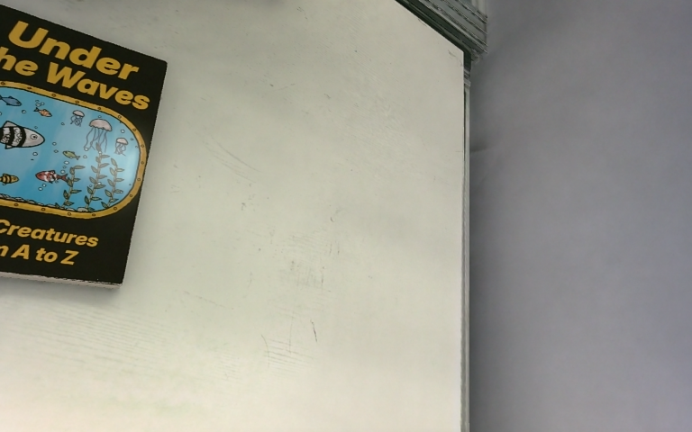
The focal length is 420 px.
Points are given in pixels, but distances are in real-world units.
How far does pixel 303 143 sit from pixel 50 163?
23.0 cm

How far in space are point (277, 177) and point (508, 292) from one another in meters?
0.327

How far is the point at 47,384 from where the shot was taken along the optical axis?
27.4cm

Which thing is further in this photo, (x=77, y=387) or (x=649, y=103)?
(x=649, y=103)

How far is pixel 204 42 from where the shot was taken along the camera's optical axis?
0.424 metres

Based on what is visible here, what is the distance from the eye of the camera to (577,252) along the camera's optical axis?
1.560 feet

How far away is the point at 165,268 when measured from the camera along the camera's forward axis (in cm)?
33.6

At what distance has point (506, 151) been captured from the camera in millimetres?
626

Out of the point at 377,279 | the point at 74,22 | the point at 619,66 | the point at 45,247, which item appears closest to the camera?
the point at 45,247

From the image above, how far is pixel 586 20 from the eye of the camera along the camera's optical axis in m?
0.588

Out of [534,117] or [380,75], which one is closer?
[380,75]

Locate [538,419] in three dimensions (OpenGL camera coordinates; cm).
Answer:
(20.3, -21.6, -44.5)

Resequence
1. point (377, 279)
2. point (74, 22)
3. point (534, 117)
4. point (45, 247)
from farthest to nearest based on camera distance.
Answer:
point (534, 117) > point (377, 279) > point (74, 22) > point (45, 247)

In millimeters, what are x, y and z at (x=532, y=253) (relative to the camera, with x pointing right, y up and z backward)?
(233, -47, -524)

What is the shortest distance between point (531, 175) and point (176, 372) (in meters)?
0.488

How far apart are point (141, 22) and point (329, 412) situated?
398mm

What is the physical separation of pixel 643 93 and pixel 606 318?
25.9cm

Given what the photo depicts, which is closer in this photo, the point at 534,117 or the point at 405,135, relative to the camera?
the point at 405,135

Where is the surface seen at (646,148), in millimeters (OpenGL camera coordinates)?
(322, 72, -451)

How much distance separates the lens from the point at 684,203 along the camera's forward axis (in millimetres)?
401

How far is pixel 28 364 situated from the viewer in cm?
27.1

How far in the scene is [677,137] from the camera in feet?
1.408

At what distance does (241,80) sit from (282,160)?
94 mm
